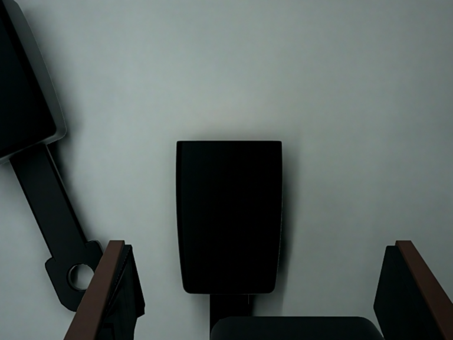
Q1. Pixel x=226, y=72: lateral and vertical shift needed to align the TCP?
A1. 0.010 m to the left, then 0.019 m up

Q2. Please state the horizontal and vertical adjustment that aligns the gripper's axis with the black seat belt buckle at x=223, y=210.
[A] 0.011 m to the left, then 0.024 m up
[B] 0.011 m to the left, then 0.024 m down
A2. [B] 0.011 m to the left, then 0.024 m down

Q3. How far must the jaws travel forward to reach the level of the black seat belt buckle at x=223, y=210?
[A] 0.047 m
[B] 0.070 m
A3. [B] 0.070 m

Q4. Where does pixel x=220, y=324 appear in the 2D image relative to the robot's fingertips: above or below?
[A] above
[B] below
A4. [B] below

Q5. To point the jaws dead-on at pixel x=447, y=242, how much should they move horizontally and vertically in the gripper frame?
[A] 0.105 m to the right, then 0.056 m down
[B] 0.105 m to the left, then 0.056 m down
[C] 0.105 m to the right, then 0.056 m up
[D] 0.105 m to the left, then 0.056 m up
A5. [A] 0.105 m to the right, then 0.056 m down

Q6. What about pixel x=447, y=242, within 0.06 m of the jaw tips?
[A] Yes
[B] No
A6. [B] No

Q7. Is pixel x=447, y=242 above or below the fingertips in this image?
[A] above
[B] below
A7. [A] above

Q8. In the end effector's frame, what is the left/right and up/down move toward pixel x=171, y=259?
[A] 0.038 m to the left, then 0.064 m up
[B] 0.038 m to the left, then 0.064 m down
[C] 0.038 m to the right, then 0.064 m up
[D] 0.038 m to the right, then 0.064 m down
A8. [B] 0.038 m to the left, then 0.064 m down

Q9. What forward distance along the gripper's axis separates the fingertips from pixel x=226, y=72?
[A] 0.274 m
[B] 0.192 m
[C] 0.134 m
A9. [C] 0.134 m

